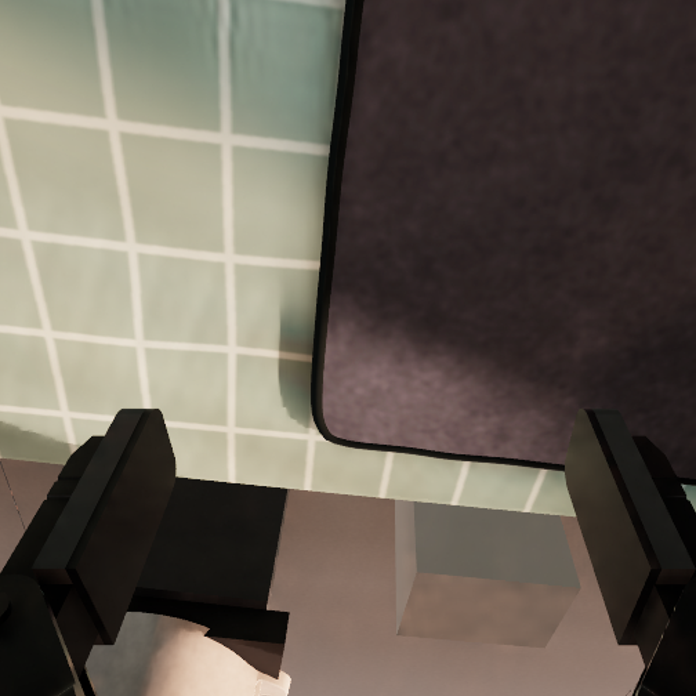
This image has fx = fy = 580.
1. Taking the spot at pixel (4,116) as the closer one, how much farther is the spot at pixel (46,439)? (in cm)
about 10 cm
2. How far from the camera would you say the spot at pixel (15,515) is? (in cm)
about 145 cm
3. What distance is the spot at pixel (325,104) from the camera at? (in cm)
about 20 cm
4. Camera distance of the spot at pixel (261,72)? (in cm)
about 19 cm
5. The spot at pixel (147,33) — depth? (in cm)
about 19 cm
6. how far away is the spot at pixel (296,120) from the camera in this shot
(in cm)
about 20 cm
